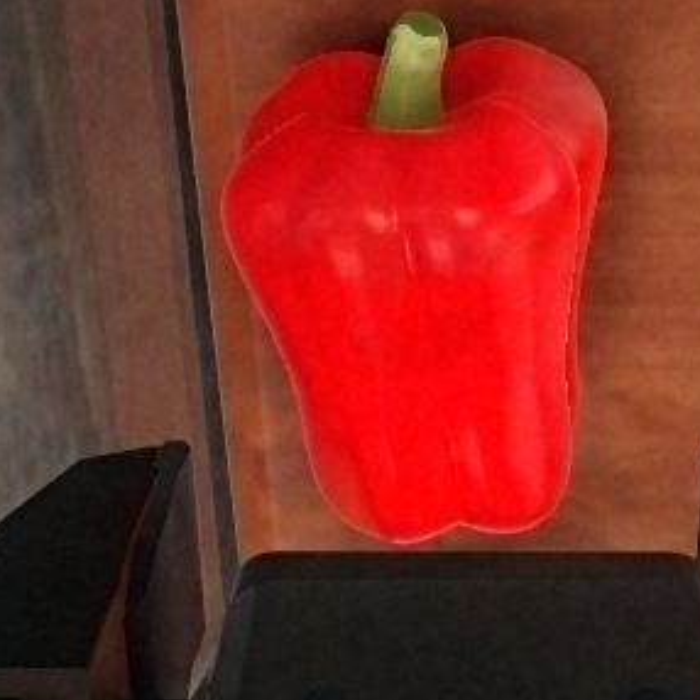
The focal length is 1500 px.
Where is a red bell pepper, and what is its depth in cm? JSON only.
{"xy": [485, 189], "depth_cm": 16.8}
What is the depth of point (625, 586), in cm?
8.3
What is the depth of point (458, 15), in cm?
20.1
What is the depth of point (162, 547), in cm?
13.3
